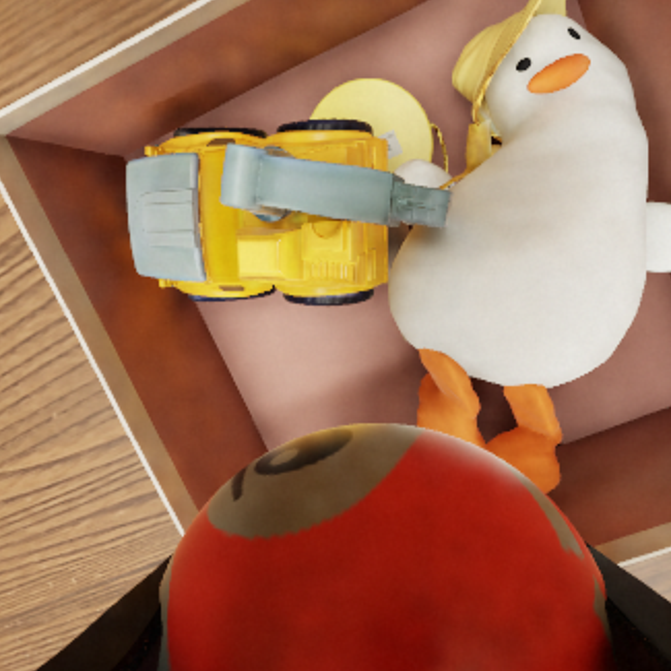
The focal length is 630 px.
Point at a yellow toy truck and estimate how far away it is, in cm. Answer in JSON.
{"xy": [331, 238], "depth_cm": 18.8}
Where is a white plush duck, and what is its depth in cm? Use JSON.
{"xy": [558, 300], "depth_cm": 17.5}
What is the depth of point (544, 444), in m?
0.222
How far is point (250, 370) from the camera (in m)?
0.276
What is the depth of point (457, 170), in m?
0.247
